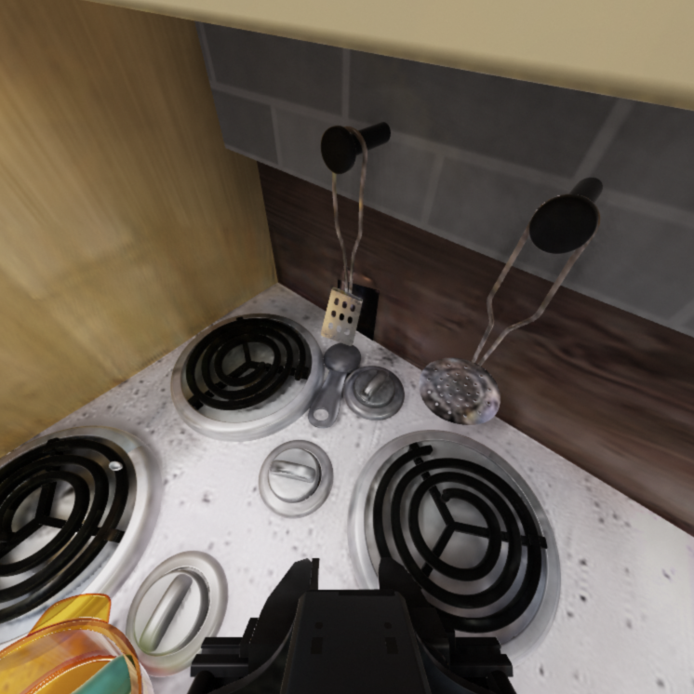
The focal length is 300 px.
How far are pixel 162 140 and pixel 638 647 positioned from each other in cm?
42.4

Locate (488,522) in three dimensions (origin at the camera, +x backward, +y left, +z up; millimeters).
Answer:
(-192, -91, -112)

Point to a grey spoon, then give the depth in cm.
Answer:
(338, 360), 28.0 cm

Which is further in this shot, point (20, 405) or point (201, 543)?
point (20, 405)

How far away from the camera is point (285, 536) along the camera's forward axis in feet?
0.649

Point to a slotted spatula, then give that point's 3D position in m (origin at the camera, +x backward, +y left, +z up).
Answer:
(337, 337), at (-0.224, 0.007, 0.007)

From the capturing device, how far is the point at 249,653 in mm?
89

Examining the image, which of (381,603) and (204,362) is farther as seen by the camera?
(204,362)

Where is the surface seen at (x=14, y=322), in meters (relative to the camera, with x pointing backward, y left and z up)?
(-0.188, 0.210, 0.016)

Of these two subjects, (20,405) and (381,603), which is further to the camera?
(20,405)

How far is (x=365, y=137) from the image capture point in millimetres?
136

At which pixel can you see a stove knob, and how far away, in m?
(376,388), 0.251 m

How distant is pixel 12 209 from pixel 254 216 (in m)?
0.165

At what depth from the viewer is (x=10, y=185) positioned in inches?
6.20

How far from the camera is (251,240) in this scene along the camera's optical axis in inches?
11.84

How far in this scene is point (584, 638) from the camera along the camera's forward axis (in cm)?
17.2

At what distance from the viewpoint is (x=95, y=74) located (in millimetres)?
162

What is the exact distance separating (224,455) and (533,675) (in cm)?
22.6

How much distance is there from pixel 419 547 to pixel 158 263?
27.7 cm

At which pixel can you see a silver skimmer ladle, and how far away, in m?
(470,388), 0.179 m

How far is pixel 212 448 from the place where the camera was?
0.232m
